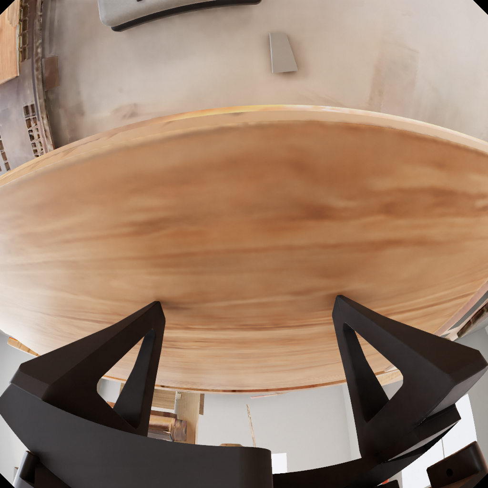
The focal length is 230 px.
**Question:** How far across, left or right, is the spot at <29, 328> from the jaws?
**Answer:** left: 25.7 centimeters

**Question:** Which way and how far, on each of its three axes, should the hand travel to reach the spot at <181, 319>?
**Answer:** left: 3.7 centimeters; down: 1.4 centimeters; forward: 0.6 centimeters

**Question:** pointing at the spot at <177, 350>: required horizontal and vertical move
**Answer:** left: 5.3 centimeters; down: 6.6 centimeters

